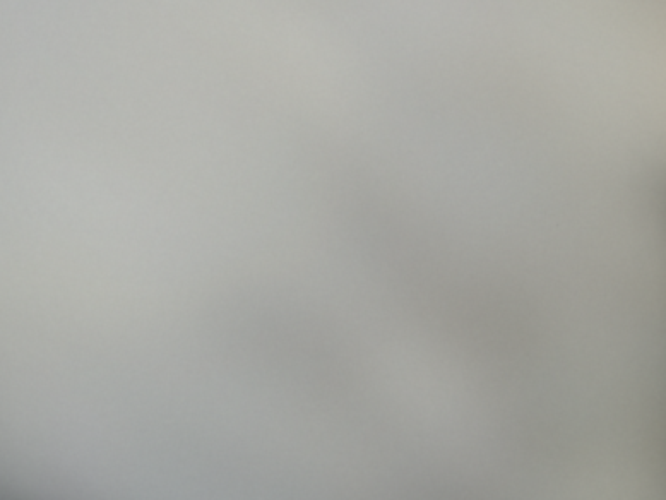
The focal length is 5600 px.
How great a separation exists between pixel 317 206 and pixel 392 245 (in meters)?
0.07

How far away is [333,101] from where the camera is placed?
4572 millimetres

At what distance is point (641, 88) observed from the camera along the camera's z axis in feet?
14.49

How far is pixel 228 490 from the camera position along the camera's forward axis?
4.97 meters

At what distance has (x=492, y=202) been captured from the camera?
4578 millimetres

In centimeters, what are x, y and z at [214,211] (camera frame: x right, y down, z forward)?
(-10.0, -3.3, 472.4)

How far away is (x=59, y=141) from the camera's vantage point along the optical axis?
474.3 cm

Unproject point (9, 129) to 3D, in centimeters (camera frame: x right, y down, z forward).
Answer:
(-27.5, -10.3, 475.8)

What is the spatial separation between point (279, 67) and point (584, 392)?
390mm

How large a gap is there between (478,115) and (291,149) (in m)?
0.19

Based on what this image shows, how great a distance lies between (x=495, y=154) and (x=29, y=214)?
19.23 inches

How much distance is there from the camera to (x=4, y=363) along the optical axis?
4978mm

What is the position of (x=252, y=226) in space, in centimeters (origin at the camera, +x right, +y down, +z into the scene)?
(-6.8, -1.9, 471.8)

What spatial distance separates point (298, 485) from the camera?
492.8cm

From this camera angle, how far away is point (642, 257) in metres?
4.55

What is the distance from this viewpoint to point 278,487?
194.54 inches
